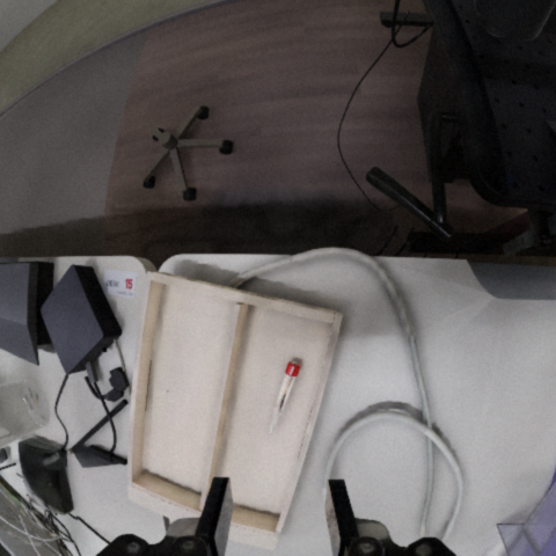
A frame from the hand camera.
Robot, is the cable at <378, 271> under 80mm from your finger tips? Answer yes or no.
No
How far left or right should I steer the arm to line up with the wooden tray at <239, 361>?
40mm to the left
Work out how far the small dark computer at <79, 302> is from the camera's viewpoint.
Approx. 309mm
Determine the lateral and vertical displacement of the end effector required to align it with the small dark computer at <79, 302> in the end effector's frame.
242mm to the left / 55mm up
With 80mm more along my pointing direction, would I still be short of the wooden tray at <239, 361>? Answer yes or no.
Yes
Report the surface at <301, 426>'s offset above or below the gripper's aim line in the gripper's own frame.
57mm down
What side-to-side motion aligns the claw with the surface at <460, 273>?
164mm to the right
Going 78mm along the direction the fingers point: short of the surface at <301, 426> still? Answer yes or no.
Yes
